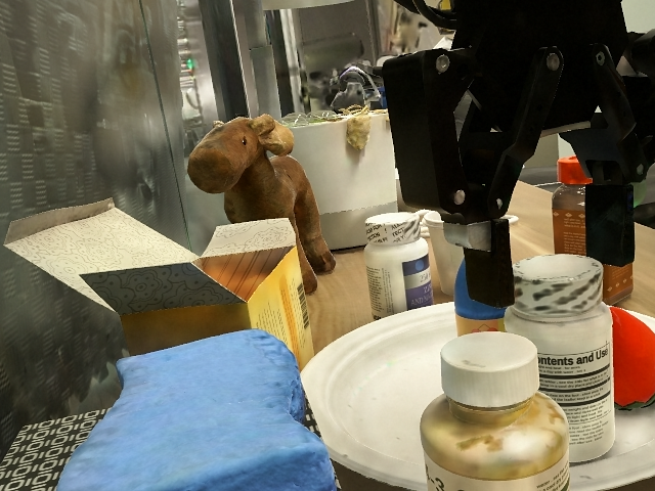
- What distance is there between the surface at <236, 335> and the brown plush moose at <251, 187>? [centimeters] No need to be exact. Number only.
= 28
- The surface at <236, 335> is how far from the camera? [centimeters] No need to be exact. Number only.
= 25
- What's the depth of the brown plush moose at <251, 187> in this frame? [centimeters] No need to be exact. Number only.
= 52
- How much distance separates the camera from the surface at <477, 265>? [centimeters] No need to be exact. Number only.
= 25
- Could you estimate how far the surface at <629, 463> is from the camera? [centimeters] No need to be exact. Number only.
= 23
